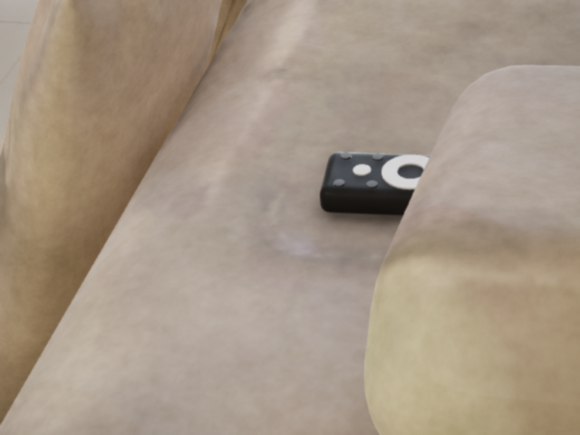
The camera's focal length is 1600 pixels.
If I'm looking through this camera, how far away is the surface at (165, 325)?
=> From the viewpoint of this photo, the surface at (165, 325) is 29.0 inches away.
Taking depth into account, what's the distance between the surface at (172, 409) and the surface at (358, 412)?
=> The 3D distance between the surface at (172, 409) and the surface at (358, 412) comes to 3.2 inches.
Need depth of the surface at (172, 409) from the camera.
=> The distance between the lens and the surface at (172, 409) is 27.2 inches.
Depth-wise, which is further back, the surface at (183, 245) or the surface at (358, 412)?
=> Between the surface at (183, 245) and the surface at (358, 412), the one lying at greater depth is the surface at (183, 245).
